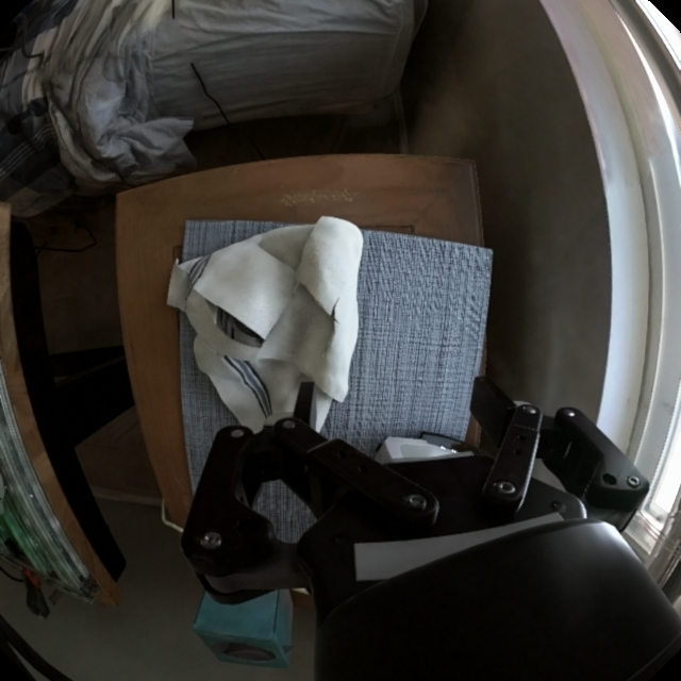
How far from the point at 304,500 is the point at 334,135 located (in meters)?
1.003

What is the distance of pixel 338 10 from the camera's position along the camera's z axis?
0.254 m

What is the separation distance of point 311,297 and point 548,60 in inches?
14.82

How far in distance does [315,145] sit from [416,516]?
1.006m

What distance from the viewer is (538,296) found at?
32.8cm

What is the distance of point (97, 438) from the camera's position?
38.48 inches

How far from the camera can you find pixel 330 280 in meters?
0.228

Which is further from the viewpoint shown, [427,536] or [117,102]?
[117,102]

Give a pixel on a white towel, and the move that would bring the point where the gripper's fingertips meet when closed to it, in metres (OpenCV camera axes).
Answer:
(303,313), offset (-0.059, -0.047, 0.086)

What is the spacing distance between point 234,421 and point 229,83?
53.3 cm

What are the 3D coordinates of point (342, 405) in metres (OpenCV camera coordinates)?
(0.002, 0.070, 0.332)

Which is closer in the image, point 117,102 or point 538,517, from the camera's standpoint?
point 538,517

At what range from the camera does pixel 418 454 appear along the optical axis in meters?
0.291

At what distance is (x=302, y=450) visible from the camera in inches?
3.82

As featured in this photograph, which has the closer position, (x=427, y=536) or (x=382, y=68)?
(x=427, y=536)

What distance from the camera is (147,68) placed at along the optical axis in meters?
0.290

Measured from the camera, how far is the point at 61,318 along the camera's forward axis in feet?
2.921

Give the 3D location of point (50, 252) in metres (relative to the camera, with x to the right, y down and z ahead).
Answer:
(-1.147, -0.347, 0.843)
